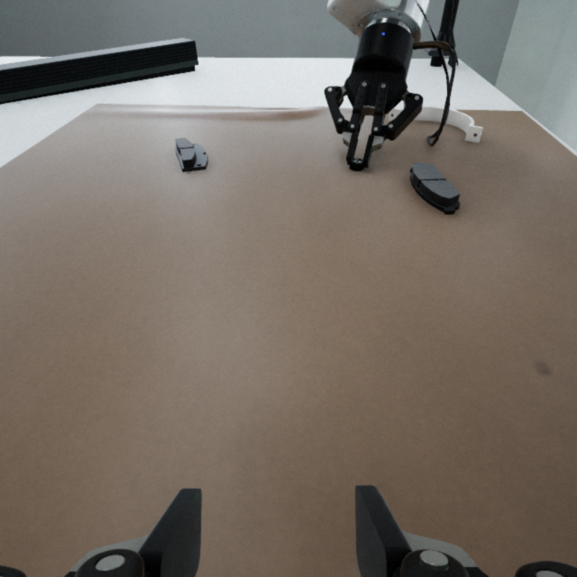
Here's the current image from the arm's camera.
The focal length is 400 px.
The depth of the dark grey block seen at (436, 195) is 451 millimeters.
Straight-line distance, the spot at pixel (57, 87) to the dark grey block seen at (436, 195): 808 millimeters.
Between the spot at pixel (230, 530) and the spot at pixel (57, 87), the greater distance from the camera belongs to the spot at pixel (57, 87).
The camera is separated from the spot at pixel (99, 460) by 230 millimeters.
